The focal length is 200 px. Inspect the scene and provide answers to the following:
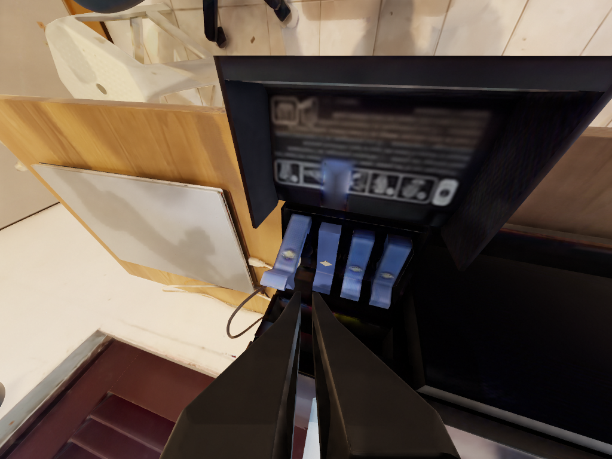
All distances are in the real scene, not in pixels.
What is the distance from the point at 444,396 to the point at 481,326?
44 mm

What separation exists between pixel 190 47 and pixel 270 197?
3.509 ft

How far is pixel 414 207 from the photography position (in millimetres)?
89

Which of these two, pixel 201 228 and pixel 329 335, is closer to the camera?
pixel 329 335

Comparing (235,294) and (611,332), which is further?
(235,294)

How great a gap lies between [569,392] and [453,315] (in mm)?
47

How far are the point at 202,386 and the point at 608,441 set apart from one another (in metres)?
0.56

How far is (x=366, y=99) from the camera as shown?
7.1 cm

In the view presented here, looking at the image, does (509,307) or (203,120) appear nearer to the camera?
(509,307)

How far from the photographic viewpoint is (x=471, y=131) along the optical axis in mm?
68

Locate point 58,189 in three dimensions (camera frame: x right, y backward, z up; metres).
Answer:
(-0.448, -0.364, 0.072)

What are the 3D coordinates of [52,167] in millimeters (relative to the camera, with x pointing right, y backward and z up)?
(-412, -327, 101)

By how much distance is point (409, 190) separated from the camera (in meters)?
0.08

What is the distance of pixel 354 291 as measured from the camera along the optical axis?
12.4cm

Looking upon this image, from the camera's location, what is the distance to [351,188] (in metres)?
0.09

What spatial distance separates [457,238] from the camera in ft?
0.26

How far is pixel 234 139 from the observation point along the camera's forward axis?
66 millimetres
